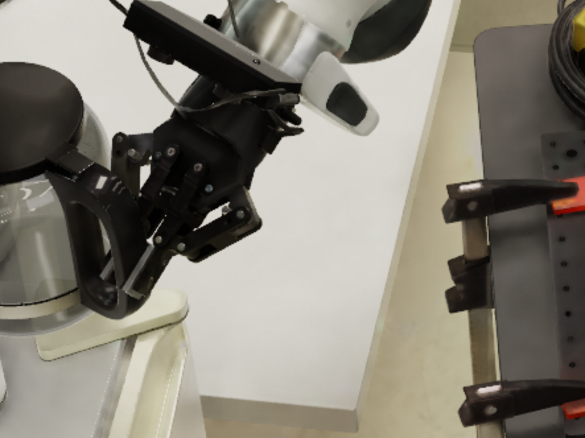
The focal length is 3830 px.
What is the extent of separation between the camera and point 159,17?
2.63m

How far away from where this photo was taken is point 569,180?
2935mm

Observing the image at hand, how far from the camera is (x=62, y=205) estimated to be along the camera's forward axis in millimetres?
2694

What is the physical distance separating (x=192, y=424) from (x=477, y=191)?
27.8cm

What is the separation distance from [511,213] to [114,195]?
408 millimetres

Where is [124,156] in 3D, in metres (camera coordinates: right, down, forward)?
(-0.119, -0.044, 2.716)

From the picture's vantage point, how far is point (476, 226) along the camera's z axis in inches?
115.31

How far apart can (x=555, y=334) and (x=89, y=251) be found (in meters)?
0.37

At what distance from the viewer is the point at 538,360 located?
283.6 cm

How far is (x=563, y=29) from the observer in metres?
3.04

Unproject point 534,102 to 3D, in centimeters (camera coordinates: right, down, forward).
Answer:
(19.1, -9.2, 302.3)

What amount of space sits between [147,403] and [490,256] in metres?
0.29

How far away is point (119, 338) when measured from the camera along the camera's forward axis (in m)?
2.85

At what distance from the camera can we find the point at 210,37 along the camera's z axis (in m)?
2.63

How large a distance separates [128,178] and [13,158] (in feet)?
0.29

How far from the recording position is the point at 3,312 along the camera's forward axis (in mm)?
2748

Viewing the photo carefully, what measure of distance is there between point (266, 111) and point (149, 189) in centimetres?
10.0

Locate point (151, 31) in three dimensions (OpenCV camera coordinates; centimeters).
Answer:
(-9.7, -12.9, 263.5)
